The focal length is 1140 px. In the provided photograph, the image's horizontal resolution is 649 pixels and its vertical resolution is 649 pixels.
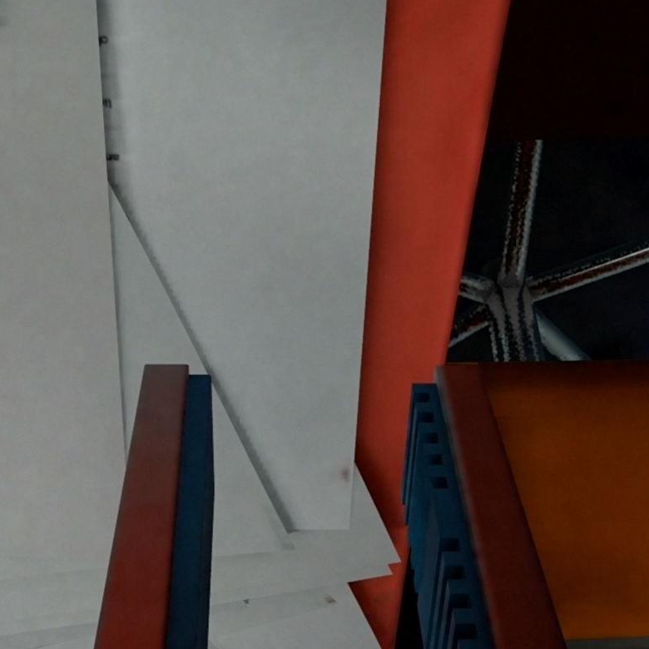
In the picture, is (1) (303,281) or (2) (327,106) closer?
(2) (327,106)

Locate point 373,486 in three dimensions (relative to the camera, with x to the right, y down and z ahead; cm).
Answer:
(1.4, 4.6, 32.6)

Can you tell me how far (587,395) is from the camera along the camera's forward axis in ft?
2.609

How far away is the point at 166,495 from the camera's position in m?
0.129

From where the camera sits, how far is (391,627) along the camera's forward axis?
39.3 centimetres

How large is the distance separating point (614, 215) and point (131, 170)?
43.23 inches

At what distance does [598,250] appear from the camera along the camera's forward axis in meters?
1.296

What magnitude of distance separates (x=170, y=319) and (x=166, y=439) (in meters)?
0.117

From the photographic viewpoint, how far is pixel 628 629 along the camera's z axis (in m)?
1.006

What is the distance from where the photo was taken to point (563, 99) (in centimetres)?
73.1

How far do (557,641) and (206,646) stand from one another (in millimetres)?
43

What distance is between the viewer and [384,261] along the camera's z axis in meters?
0.257

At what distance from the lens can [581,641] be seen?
1019mm

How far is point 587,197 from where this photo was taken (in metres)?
1.236

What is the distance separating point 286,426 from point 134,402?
39mm

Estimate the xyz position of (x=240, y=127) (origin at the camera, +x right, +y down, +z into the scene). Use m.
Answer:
(-0.016, -0.037, 0.214)

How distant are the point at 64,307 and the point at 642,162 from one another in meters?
1.045

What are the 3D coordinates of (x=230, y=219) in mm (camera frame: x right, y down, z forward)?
(-19, -22, 231)

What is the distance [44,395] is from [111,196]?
6.5 centimetres
